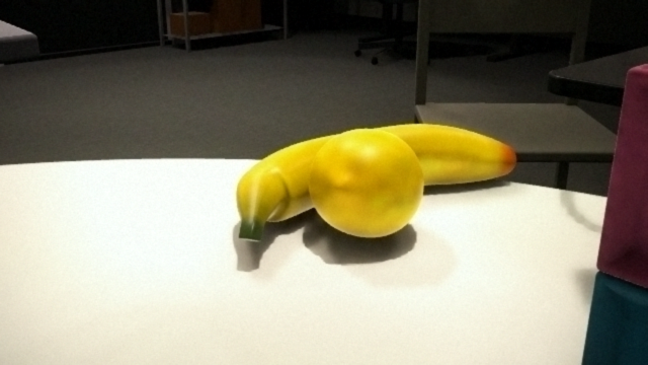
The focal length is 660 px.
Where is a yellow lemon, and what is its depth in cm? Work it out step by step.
Position in the image: (375, 169)
Opposite edges: (309, 183), (424, 183)
Apparent size = 424 − 309 = 115 px
Physical size ≈ 5.3 cm
Depth = focal length × physical size / apparent size = 660 × 5.3 / 115 = 30.4 cm
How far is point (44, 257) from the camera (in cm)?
30.3
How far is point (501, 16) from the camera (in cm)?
167.5
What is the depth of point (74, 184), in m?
0.39
